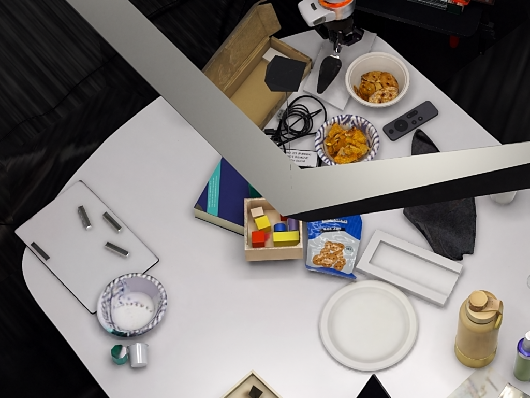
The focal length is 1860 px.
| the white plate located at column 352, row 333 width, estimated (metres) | 0.22 |
